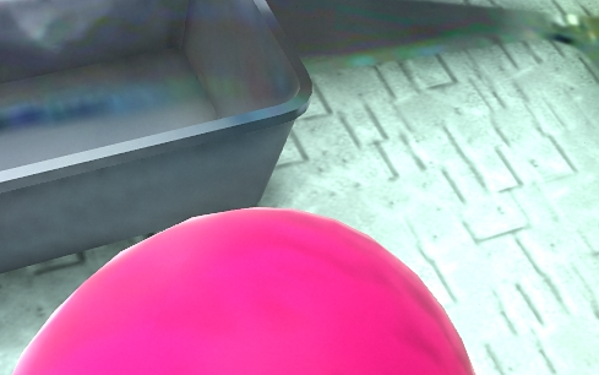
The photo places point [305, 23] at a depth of 23in.
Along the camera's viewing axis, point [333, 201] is 20in out.
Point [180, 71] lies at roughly 21in from the camera.
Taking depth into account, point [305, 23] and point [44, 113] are 6in apart.
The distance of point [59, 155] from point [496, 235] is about 8in.
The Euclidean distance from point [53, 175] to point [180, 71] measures 6in.
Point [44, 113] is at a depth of 20in.
